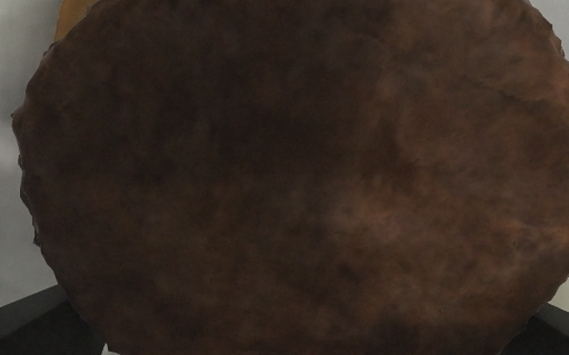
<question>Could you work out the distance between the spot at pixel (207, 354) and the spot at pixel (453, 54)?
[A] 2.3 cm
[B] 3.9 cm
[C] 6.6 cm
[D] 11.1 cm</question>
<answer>C</answer>
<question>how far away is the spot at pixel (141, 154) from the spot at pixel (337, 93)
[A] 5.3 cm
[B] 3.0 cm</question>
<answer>B</answer>
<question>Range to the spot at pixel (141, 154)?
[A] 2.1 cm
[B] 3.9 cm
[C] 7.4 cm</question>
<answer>C</answer>
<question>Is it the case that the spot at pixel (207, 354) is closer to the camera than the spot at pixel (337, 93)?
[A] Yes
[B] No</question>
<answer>B</answer>
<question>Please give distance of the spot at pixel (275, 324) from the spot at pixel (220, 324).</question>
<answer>1.0 cm</answer>
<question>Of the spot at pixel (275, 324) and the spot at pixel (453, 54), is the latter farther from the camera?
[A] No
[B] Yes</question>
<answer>A</answer>
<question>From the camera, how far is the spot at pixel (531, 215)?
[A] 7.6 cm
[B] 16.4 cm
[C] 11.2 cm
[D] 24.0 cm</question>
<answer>A</answer>
